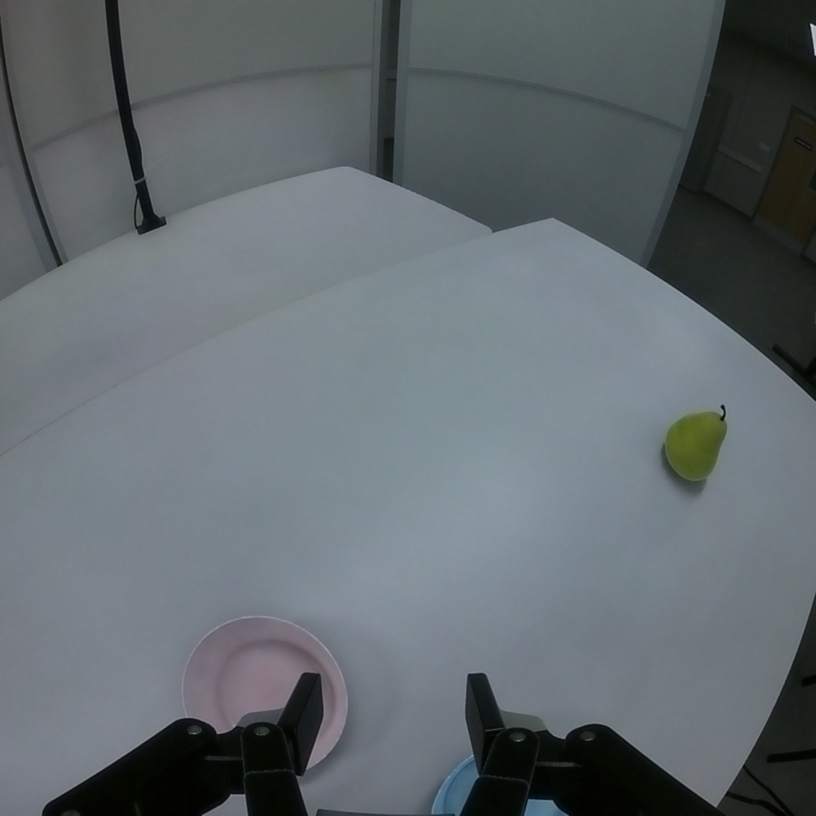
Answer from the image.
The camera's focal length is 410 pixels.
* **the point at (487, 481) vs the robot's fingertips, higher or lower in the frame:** Higher.
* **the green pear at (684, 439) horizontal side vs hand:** Right.
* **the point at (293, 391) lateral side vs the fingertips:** Left.
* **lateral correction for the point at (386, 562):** Left: 13 mm.
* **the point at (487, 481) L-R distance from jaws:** Right: 83 mm.
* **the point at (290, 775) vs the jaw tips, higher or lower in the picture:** Lower.
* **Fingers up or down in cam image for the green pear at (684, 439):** Up.
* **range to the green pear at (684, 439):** 376 mm.
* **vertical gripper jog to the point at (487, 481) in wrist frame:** Up: 67 mm.
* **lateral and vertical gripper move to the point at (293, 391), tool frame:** Left: 126 mm / up: 165 mm.
